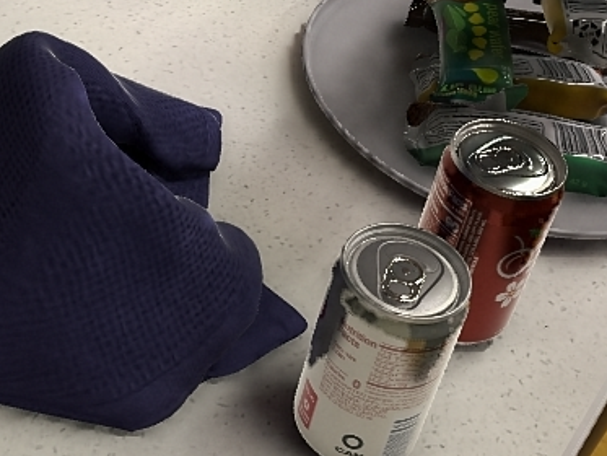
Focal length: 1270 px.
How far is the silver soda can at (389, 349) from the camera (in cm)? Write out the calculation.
Physical size ≈ 5.6 cm
Edges: (316, 325), (445, 369)
Size in the image = sqrt((445 - 316)^2 + (369 - 325)^2) = 136 px
Depth = focal length * physical size / size in the image = 1270 * 5.6 / 136 = 52.3 cm
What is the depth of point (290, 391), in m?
0.593
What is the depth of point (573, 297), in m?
0.667
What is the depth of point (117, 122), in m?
0.629
